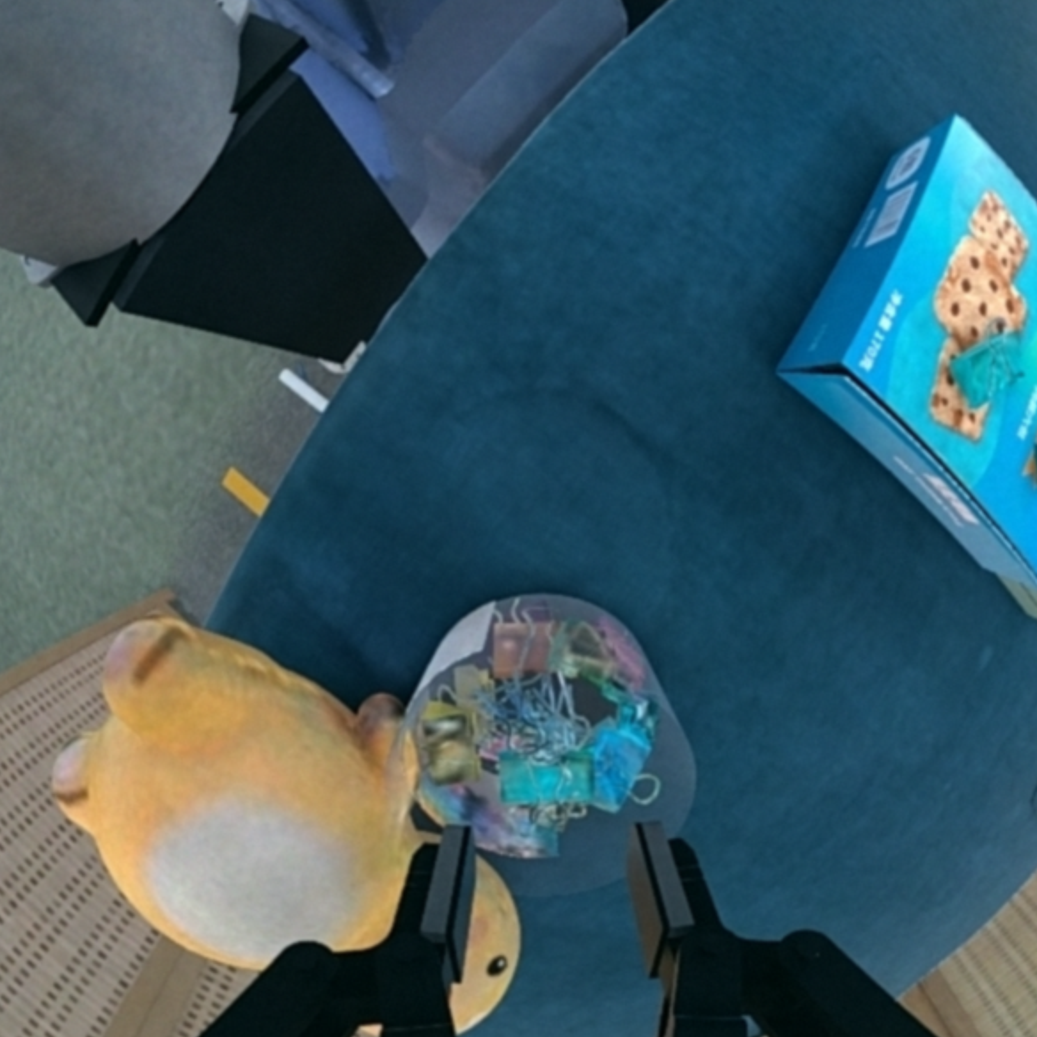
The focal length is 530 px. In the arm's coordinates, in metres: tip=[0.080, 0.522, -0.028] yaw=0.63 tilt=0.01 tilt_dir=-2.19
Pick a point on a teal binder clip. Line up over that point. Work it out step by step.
Teal binder clip: at (519, 776)
Spot straight below the gripper: (549, 758)
Gap right in the image ≈ -0.010 m
Gap up in the image ≈ -0.011 m
Image right, in the arm's axes = (cos(yaw), sin(yaw)) = (cos(0.63), sin(0.63)) = (0.808, 0.589)
Image up, in the arm's axes = (-sin(yaw), cos(yaw)) = (-0.589, 0.808)
Move = gap right × image right + gap up × image up = -0.010 × (0.808, 0.589) + (-0.011) × (-0.589, 0.808) = (-0.002, -0.015) m
New position = tip + move = (0.080, 0.522) + (-0.002, -0.015) = (0.078, 0.507) m
Distance to move = √((-0.002)² + (-0.015)²) = 0.015 m
Lined up before the move (within 0.02 m)? 0.015 < 0.02, so yes
